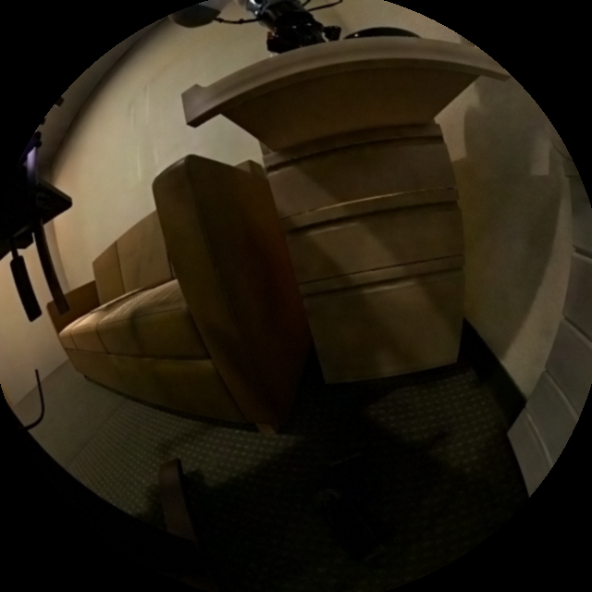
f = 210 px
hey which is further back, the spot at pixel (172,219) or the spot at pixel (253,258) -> the spot at pixel (253,258)
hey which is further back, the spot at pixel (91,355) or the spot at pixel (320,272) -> the spot at pixel (91,355)
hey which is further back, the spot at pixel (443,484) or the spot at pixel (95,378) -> the spot at pixel (95,378)
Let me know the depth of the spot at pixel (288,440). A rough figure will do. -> 49 cm
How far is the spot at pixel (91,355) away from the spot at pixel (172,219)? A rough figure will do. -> 102 cm
